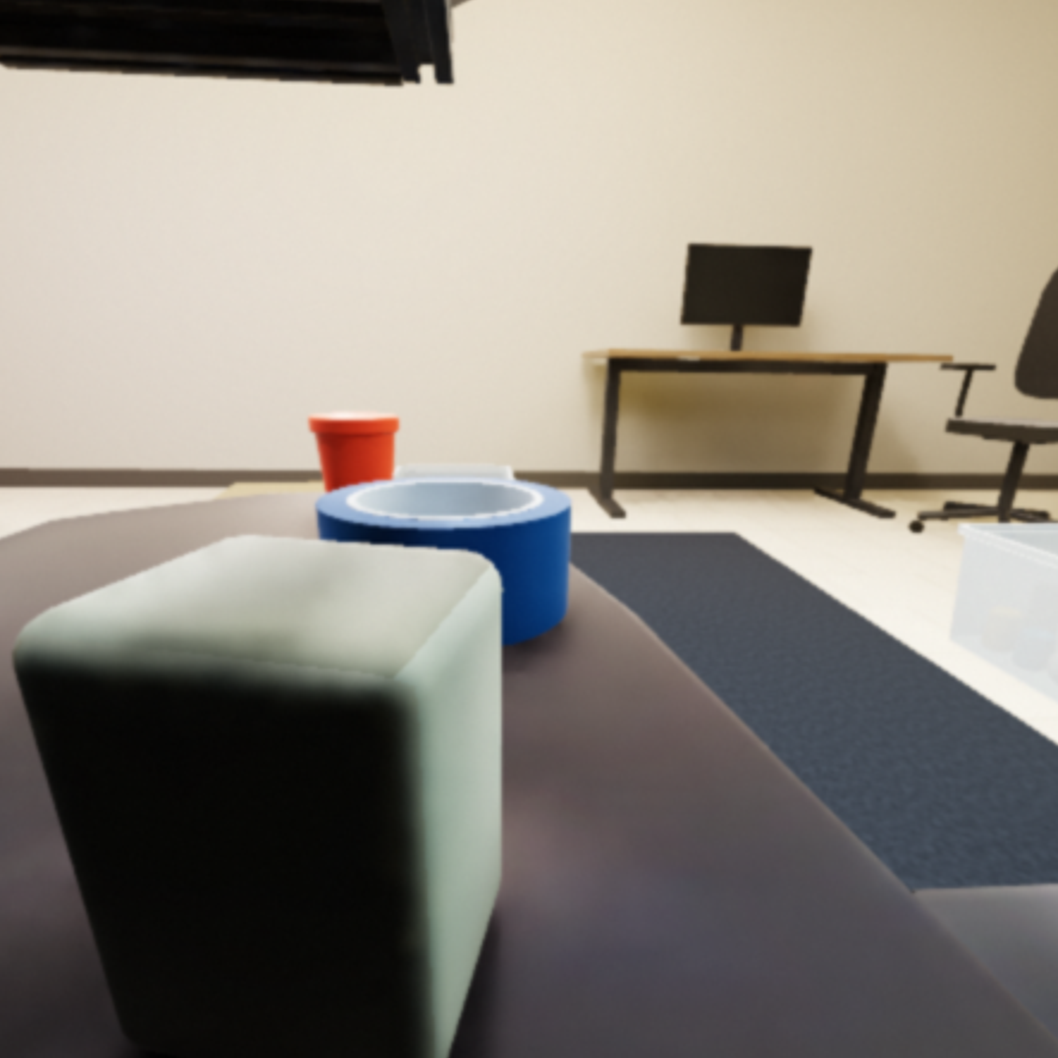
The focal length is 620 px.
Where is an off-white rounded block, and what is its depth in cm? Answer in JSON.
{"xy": [197, 763], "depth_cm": 6.8}
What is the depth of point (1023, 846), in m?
0.915
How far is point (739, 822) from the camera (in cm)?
14.3
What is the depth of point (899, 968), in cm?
10.8
